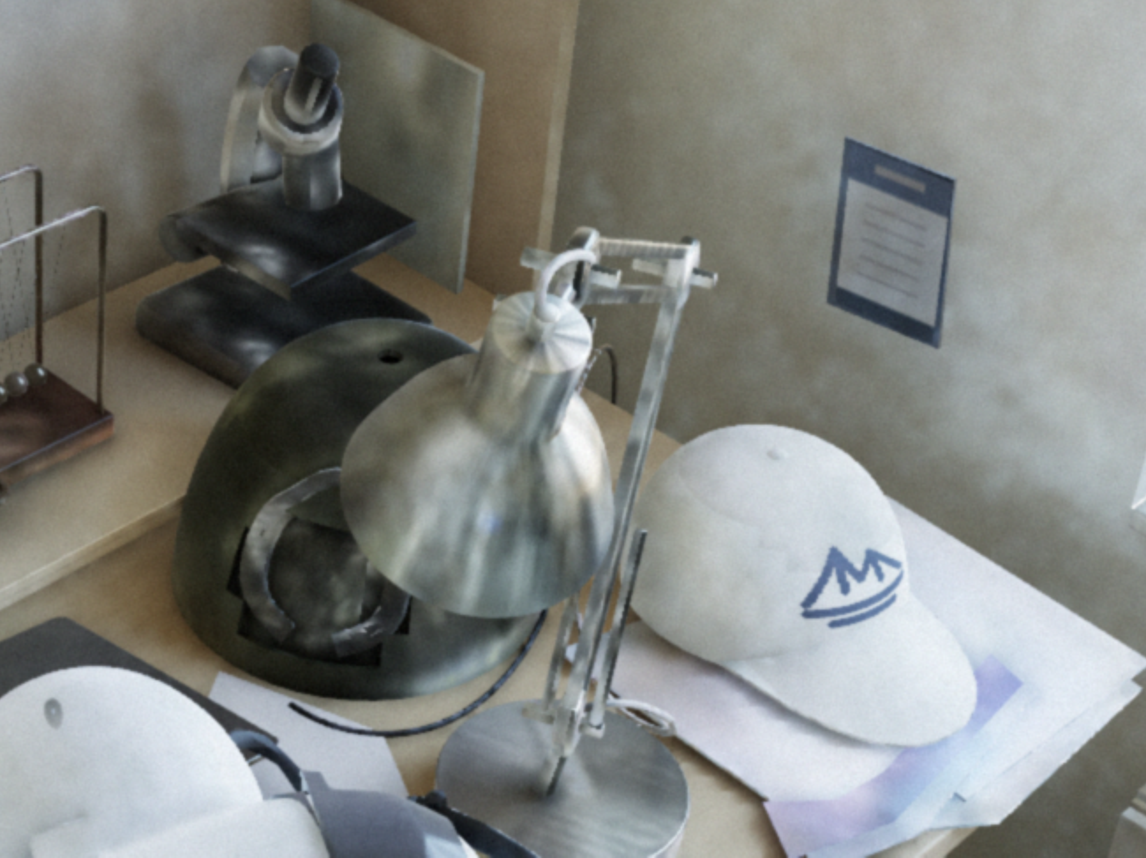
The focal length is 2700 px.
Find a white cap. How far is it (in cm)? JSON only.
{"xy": [783, 603], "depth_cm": 182.0}
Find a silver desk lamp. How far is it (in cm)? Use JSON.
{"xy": [494, 532], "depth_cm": 133.6}
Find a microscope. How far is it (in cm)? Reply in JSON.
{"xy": [242, 305], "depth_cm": 208.9}
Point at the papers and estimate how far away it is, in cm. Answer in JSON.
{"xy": [1062, 650], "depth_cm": 190.9}
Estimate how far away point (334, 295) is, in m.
2.104
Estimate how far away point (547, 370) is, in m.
1.281
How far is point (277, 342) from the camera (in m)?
2.060
